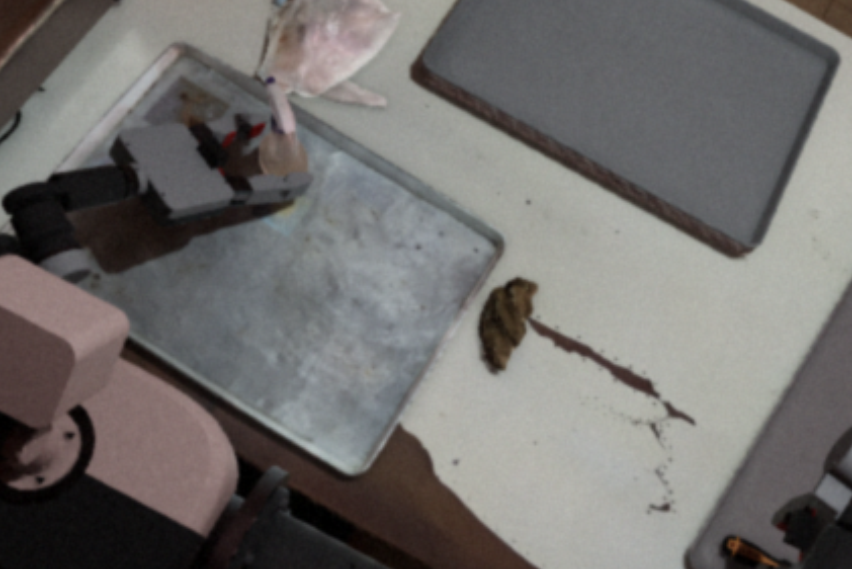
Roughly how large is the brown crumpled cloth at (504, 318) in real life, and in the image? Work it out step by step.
Real size ≈ 15.1 cm
Edge pixels: (489, 364), (518, 277)
Apparent size = sqrt((518 - 489)^2 + (364 - 277)^2) = 92 px
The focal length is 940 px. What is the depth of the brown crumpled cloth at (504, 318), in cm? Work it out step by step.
Depth = focal length * real size / apparent size = 940 * 15.1 / 92 = 154.3 cm
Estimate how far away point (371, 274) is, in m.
1.49
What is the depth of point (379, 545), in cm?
216.9
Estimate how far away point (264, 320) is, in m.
1.43
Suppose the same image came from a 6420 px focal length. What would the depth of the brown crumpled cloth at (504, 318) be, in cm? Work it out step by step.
Depth = focal length * real size / apparent size = 6420 * 15.1 / 92 = 1053.7 cm
